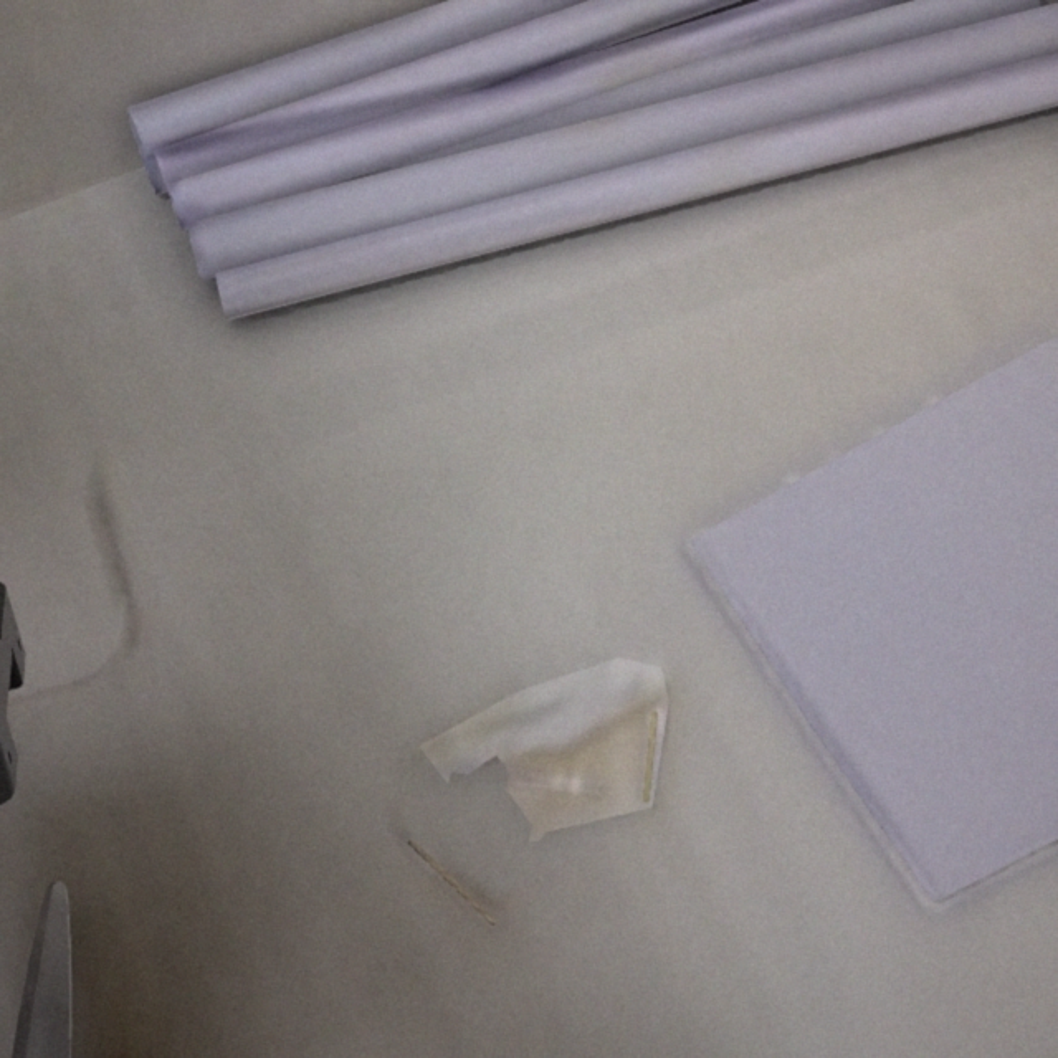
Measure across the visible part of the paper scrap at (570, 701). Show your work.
Actual size ≈ 5.3 cm
Edge pixels: (429, 759), (657, 666)
Apparent size = √((657 − 429)² + (759 − 666)²) = 246 px
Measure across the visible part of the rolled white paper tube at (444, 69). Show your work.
Actual size ≈ 1.0 cm
Edge pixels: (439, 53), (453, 95)
Apparent size = √((453 − 439)² + (95 − 53)²) = 44 px
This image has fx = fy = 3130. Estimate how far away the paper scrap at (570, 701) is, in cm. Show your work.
Depth = focal length × actual size ÷ apparent size = 3130 × 5.3 ÷ 246 = 67.4 cm
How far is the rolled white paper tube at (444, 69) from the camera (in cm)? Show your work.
Depth = focal length × actual size ÷ apparent size = 3130 × 1.0 ÷ 44 = 71.1 cm
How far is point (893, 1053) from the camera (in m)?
0.63
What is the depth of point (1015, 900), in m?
0.64
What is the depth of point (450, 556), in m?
0.69
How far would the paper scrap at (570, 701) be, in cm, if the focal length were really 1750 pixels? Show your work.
Depth = focal length × actual size ÷ apparent size = 1750 × 5.3 ÷ 246 = 37.7 cm
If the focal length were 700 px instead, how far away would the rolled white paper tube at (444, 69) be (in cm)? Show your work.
Depth = focal length × actual size ÷ apparent size = 700 × 1.0 ÷ 44 = 15.9 cm
